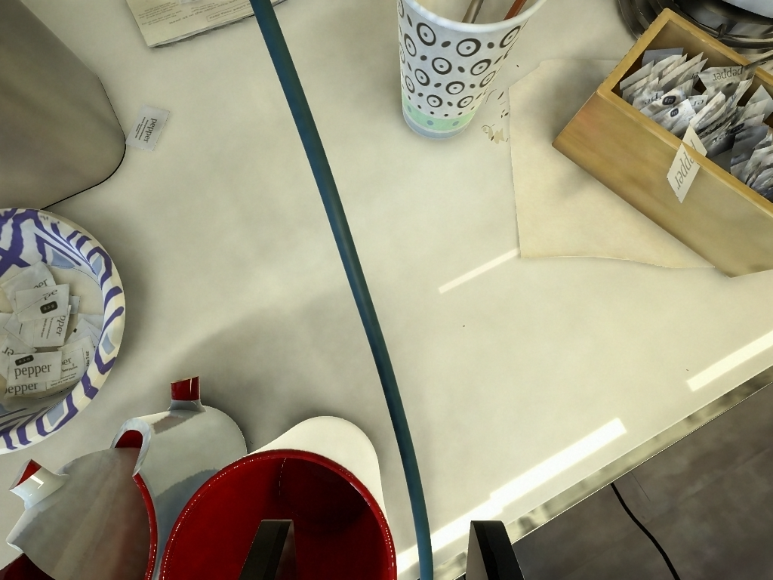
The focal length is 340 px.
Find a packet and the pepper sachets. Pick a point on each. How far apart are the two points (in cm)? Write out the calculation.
Packet: at (32, 368), depth ~ 23.7 cm
Pepper sachets: at (78, 354), depth ~ 24.1 cm
Offset in the image plane ~ 3.1 cm
Depth offset = 24.1 - 23.7 = 0.4 cm
Distance = sqrt(offset in the image plane**2 + depth offset**2) = sqrt(3.1**2 + 0.4**2) = 3.1 cm
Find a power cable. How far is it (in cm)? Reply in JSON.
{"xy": [279, 53], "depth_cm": 14.6}
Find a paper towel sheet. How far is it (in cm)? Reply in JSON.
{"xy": [543, 104], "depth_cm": 29.0}
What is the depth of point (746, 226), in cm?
22.6
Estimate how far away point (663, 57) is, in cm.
22.8
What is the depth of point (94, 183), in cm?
26.6
